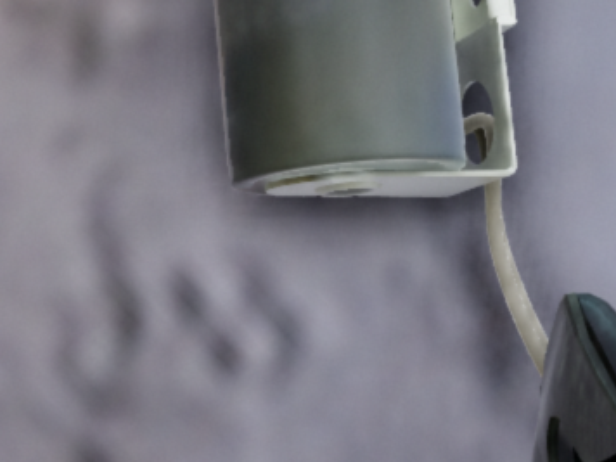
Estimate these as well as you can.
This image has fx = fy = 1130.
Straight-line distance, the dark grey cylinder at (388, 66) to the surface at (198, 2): 4.9 centimeters.
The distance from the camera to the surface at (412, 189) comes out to 17.0 centimeters.
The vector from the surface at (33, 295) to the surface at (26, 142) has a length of 2.5 centimeters.
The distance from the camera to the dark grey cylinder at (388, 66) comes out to 15.0 centimeters.
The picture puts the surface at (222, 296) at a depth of 18.2 centimeters.
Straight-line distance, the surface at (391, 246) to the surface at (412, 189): 1.5 centimeters.
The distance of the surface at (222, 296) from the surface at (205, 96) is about 3.3 centimeters.
